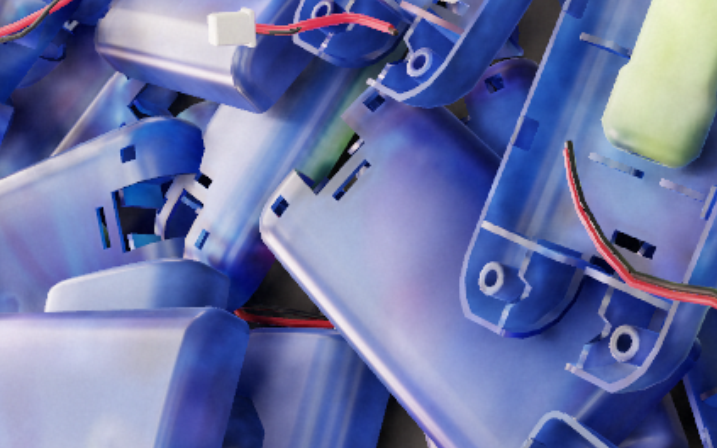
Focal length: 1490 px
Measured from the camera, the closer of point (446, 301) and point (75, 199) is point (446, 301).
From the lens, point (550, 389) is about 231 millimeters away.
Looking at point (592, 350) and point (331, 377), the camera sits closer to point (592, 350).
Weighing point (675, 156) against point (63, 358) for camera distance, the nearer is point (675, 156).
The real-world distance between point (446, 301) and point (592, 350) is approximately 39 millimeters.
